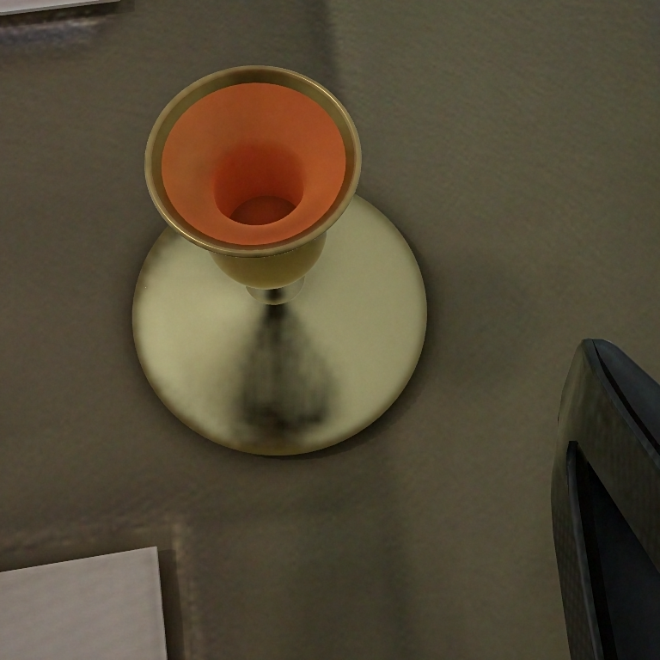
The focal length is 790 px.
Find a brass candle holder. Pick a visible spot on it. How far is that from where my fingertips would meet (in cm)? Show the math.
Where the fingertips would meet: at (235, 380), depth ~ 9.9 cm
Brass candle holder: at (331, 336), depth ~ 17.7 cm
Ahead = object depth - fingertip depth = 17.7 - 9.9 = 7.8 cm
Right of the fingertips ~ 1.2 cm
Down from the fingertips ~ -0.5 cm
Distance = sqrt(ahead**2 + right**2 + down**2) = sqrt(7.8**2 + 1.2**2 + (-0.5)**2) = 7.9 cm
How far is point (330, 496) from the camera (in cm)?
18.3
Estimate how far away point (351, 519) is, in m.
0.181
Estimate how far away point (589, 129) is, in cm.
21.4
